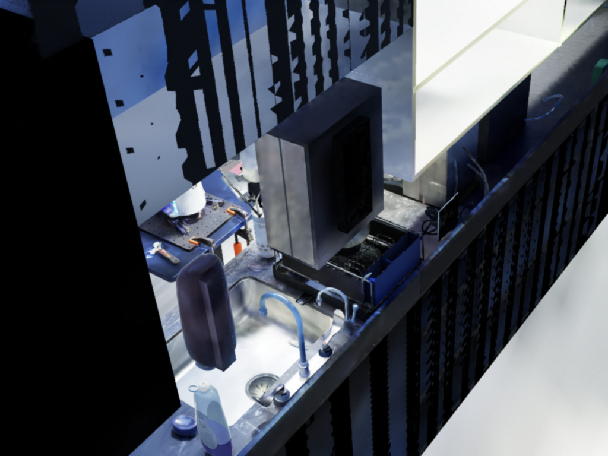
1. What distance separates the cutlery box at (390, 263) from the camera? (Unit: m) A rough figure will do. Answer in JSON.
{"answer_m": 2.6}
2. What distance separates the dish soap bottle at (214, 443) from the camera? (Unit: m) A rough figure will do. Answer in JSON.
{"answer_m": 2.3}
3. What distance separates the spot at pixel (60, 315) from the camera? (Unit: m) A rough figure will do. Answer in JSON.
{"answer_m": 1.5}
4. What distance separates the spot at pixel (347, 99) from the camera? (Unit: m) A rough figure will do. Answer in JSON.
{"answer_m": 2.2}
